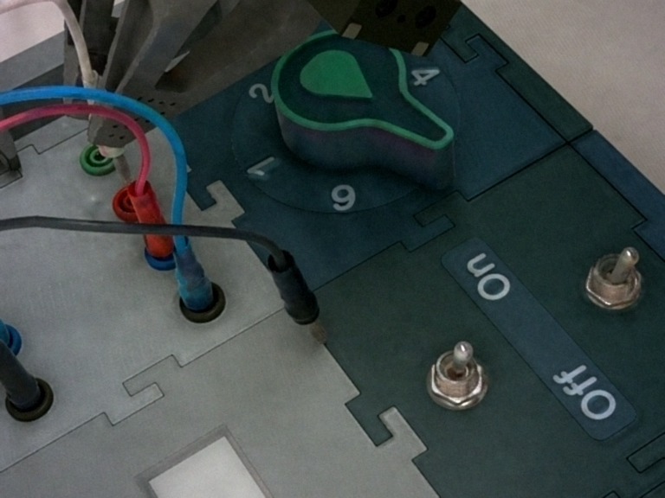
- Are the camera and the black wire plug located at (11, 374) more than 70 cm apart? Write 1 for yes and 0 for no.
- 0
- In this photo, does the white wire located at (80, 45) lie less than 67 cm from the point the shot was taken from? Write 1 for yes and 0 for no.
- 1
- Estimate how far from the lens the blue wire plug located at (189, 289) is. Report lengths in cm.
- 38.4 cm.
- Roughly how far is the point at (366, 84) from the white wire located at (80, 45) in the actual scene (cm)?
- 9.1 cm.
